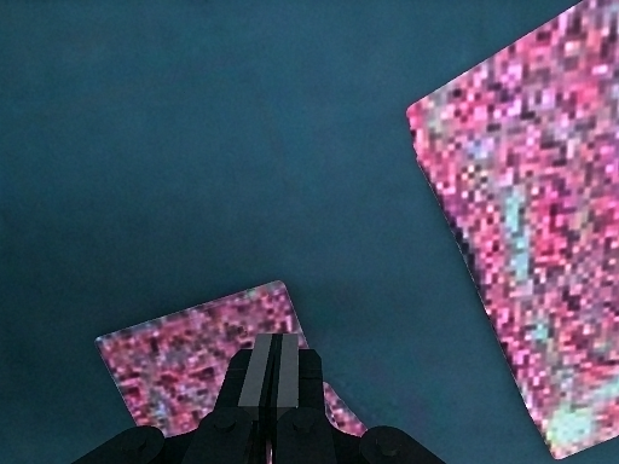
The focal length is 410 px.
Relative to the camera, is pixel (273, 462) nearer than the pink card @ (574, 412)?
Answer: yep
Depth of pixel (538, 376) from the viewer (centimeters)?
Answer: 17.6 centimeters
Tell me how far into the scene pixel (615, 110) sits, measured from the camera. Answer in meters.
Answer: 0.145 meters
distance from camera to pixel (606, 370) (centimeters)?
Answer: 17.5 centimeters
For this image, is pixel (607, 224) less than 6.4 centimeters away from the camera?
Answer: nope
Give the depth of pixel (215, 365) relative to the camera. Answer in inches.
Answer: 6.9 inches
